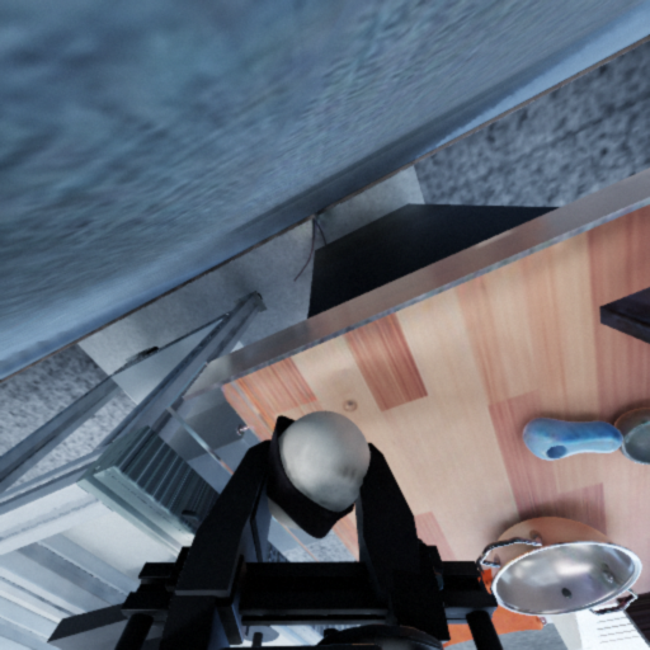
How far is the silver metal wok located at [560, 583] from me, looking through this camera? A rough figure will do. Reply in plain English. 21 cm or so.
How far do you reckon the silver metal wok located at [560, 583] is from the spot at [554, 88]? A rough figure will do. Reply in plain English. Just about 76 cm.
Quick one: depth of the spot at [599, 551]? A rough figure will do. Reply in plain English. 19 cm from the camera.
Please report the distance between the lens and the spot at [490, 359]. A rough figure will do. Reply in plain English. I'd say 14 cm.
